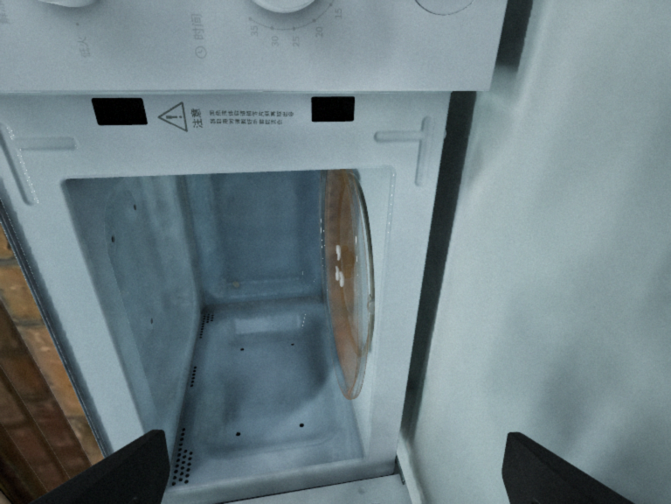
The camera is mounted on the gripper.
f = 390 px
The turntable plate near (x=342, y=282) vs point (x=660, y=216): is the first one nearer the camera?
No
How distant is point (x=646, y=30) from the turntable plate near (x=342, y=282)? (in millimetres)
294 millimetres
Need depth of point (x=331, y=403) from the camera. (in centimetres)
42.7 centimetres
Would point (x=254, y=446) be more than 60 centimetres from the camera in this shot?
No
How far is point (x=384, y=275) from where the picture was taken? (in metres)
0.264 metres
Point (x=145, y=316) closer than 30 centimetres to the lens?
No
